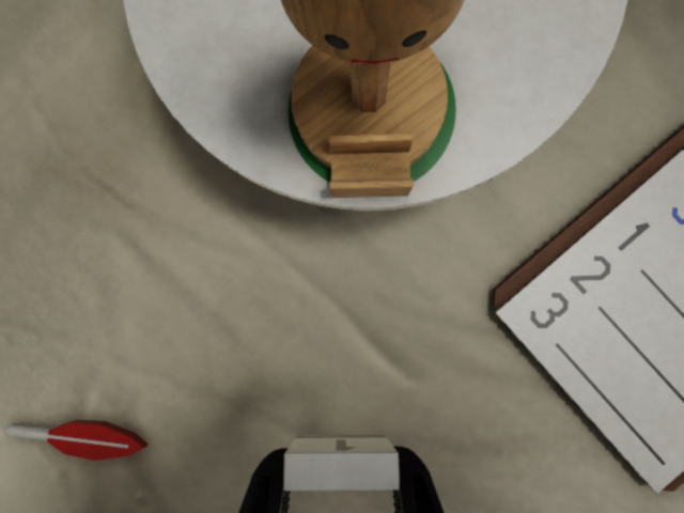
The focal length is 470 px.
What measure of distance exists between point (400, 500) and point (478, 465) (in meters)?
0.151

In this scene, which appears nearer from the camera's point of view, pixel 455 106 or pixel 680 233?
pixel 455 106

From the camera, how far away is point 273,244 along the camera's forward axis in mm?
245

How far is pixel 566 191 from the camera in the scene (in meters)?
0.240

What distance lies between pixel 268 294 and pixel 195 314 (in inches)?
1.57

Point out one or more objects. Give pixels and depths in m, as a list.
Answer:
- stand (394, 102): 0.156 m
- number (351, 451): 0.108 m
- clipboard (613, 192): 0.232 m
- feather (97, 448): 0.237 m

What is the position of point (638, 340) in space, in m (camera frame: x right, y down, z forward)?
(0.141, 0.040, 0.225)

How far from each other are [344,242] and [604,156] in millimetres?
139

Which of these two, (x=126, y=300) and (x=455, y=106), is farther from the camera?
(x=126, y=300)

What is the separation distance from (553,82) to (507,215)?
0.089 metres

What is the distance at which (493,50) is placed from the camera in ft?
0.534

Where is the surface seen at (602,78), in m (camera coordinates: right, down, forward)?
(0.133, -0.091, 0.242)

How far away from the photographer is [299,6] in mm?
81

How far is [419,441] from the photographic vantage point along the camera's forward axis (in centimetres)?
23.7

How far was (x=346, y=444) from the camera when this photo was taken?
12.0 centimetres

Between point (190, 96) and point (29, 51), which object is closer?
point (190, 96)

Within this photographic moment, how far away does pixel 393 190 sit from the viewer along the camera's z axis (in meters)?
0.151

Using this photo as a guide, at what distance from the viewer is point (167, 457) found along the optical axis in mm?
242
